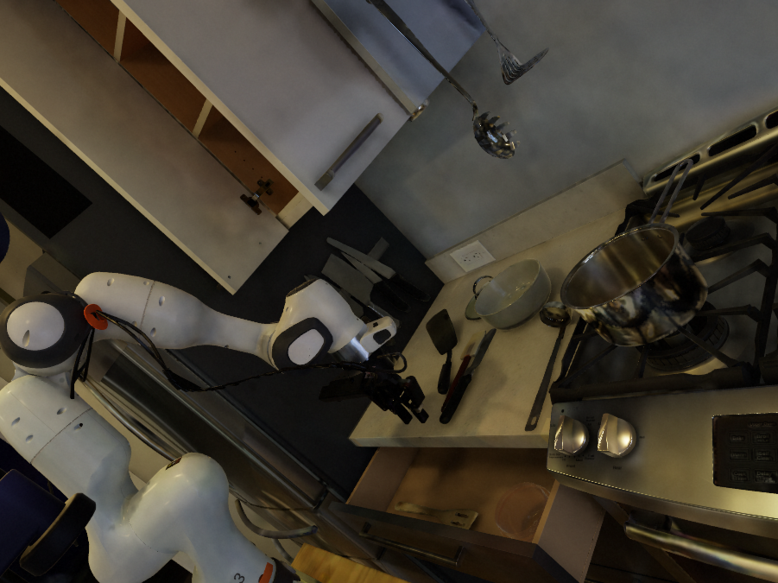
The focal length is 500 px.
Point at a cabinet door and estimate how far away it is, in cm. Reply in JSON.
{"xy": [230, 233], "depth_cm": 125.4}
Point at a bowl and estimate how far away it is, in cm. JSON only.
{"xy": [519, 307], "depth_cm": 106.8}
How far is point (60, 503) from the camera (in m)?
0.236
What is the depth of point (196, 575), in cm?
75.5
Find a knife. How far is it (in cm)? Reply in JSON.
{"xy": [456, 395], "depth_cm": 107.8}
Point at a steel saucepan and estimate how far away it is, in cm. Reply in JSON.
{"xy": [653, 298], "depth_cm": 67.1}
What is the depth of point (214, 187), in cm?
128.3
